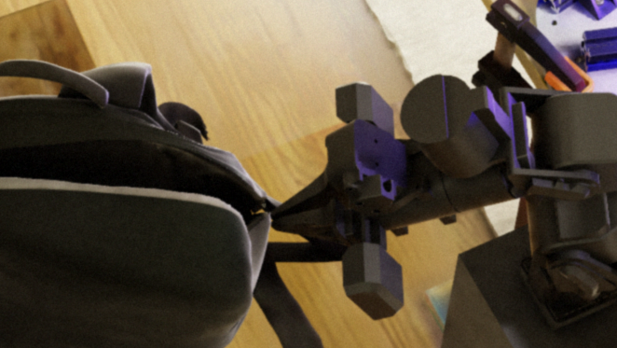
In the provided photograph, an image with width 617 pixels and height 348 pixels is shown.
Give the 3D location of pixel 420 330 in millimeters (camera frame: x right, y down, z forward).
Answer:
(142, 199, 2543)

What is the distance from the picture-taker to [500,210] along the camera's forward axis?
102.98 inches

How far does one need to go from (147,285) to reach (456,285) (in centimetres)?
47.4

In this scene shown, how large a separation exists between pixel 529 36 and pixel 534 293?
22.2cm

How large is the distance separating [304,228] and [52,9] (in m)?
0.41

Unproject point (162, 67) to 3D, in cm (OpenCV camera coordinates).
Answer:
(-19.9, -14.5, 272.7)

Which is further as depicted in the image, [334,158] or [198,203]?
[334,158]

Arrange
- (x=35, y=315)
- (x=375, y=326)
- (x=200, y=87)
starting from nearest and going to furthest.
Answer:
(x=35, y=315), (x=375, y=326), (x=200, y=87)

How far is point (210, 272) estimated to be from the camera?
1390 mm

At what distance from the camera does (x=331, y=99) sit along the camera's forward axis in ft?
8.88

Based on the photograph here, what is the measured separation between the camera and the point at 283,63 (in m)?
2.73

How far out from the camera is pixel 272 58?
2.74 metres

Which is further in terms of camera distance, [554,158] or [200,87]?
[200,87]

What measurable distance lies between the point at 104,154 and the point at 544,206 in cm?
38.5

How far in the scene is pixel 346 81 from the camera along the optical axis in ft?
8.93

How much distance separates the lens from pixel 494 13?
5.451 ft

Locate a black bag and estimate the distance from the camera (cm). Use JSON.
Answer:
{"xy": [141, 187], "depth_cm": 149.7}

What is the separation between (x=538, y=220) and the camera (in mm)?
1606
